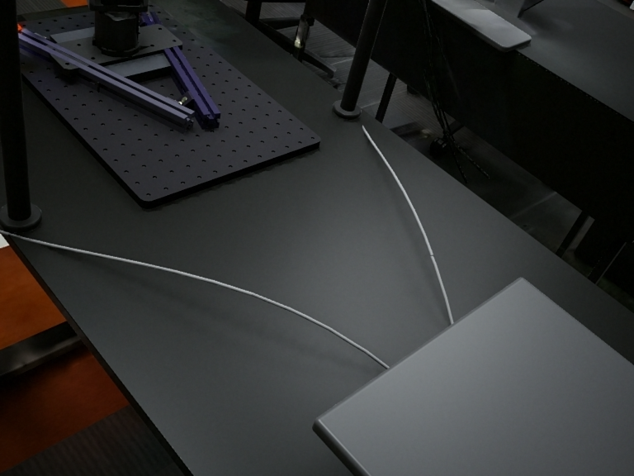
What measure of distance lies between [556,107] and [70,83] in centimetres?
94.9

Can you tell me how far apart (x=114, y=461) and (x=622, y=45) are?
4.686 feet

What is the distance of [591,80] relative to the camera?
141.6 centimetres

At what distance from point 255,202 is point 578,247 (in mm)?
1570

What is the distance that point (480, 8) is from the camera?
5.002 feet

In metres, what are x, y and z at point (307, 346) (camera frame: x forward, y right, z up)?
(0.754, -0.010, -0.118)

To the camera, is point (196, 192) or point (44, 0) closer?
point (196, 192)

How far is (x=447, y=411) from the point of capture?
59.1 centimetres

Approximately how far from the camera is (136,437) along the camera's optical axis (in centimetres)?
144.4

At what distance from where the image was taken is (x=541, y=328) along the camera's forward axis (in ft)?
2.267

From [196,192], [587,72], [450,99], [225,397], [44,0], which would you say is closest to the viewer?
[225,397]

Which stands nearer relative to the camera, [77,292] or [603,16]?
[77,292]

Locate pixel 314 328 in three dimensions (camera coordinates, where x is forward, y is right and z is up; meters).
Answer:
(0.775, -0.003, -0.101)

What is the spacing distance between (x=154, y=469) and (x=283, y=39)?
1645mm

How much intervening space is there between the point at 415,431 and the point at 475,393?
75mm

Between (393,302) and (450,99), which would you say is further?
(450,99)

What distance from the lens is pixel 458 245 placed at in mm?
938

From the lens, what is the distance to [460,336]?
658 mm

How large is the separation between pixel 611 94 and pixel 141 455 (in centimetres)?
119.4

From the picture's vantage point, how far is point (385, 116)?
257.8 cm

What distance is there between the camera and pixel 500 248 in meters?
0.955

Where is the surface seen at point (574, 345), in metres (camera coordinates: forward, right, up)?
(0.684, 0.253, -0.105)

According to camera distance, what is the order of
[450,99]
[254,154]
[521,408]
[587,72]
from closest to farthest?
[521,408] → [254,154] → [587,72] → [450,99]
